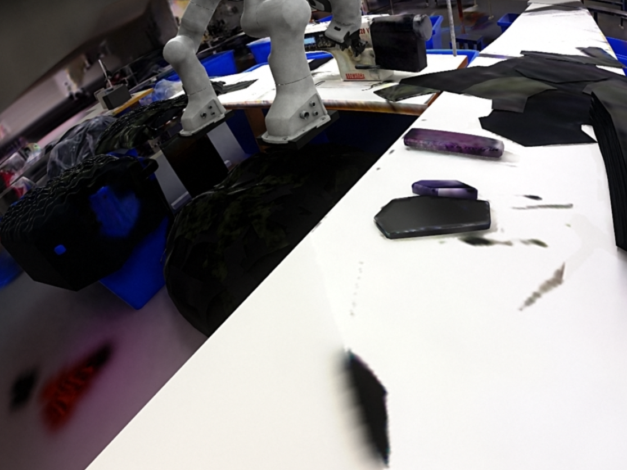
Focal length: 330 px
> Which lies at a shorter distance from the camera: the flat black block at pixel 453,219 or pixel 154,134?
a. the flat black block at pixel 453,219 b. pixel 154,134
a.
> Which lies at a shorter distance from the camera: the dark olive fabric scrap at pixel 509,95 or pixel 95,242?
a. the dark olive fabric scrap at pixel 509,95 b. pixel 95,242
a.
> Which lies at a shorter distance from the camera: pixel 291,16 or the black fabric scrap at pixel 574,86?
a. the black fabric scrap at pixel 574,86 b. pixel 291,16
b.
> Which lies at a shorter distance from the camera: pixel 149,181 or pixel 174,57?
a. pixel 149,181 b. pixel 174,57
b.
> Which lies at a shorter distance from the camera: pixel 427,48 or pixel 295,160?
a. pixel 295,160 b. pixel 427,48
a.
